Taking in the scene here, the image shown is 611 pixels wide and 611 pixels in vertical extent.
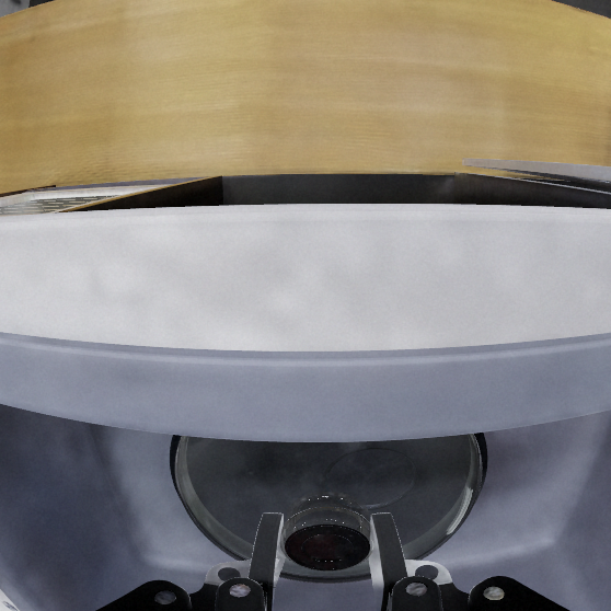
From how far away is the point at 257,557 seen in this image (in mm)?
102

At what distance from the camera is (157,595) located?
0.078m

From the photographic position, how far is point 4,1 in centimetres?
61.5

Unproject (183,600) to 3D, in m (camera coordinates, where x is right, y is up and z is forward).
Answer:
(-0.029, -0.071, 0.078)

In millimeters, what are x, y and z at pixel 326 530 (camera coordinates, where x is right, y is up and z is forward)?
(6, -71, 116)

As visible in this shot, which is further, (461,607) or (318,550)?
(318,550)

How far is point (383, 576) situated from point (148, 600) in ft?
0.196

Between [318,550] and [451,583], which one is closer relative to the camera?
[451,583]

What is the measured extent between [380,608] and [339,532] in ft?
0.097

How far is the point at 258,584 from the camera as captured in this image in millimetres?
87

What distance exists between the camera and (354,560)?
0.122 m

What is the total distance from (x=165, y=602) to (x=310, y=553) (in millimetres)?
58

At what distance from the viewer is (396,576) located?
0.092m

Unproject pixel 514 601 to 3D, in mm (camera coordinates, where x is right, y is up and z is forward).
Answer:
(47, -72, 70)

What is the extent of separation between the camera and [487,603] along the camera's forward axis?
72mm

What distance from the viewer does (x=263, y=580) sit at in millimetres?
91

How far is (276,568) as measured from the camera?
117 mm

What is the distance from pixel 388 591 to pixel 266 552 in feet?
0.118
